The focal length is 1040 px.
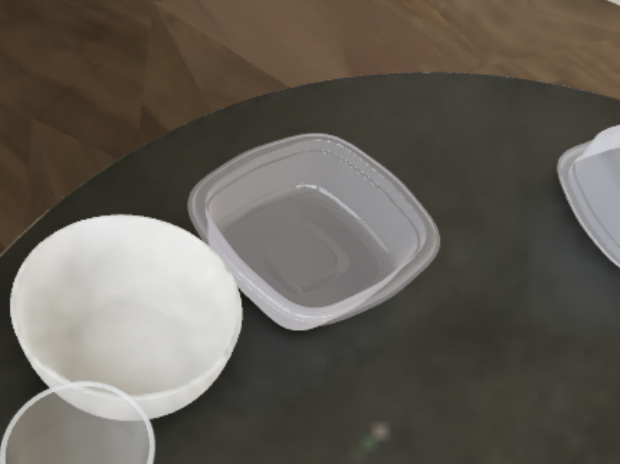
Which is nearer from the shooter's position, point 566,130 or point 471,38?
point 566,130

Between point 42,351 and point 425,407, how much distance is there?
0.982ft

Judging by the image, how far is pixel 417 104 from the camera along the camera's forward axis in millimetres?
1042

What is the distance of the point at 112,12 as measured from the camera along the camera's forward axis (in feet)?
6.958

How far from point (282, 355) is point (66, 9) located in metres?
1.446

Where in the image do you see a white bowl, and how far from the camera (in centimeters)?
[144, 286], 83.5 centimeters

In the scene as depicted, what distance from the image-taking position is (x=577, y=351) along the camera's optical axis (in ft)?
2.924

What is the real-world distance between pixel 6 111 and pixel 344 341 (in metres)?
1.242

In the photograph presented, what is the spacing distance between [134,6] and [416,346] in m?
1.458

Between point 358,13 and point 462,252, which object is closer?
point 462,252

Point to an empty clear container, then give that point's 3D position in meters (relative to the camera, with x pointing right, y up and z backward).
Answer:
(357, 239), at (0.042, -0.006, -0.925)

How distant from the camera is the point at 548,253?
0.952 metres

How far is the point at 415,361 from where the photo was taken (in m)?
0.860

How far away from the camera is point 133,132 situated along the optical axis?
6.356 ft

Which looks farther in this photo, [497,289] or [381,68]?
[381,68]

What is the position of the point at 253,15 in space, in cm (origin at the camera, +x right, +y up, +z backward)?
(-11.7, 45.3, -218.8)

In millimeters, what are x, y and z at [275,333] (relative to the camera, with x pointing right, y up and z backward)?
(-28, -83, -855)

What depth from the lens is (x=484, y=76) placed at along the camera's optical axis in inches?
42.60

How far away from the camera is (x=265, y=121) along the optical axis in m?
0.994
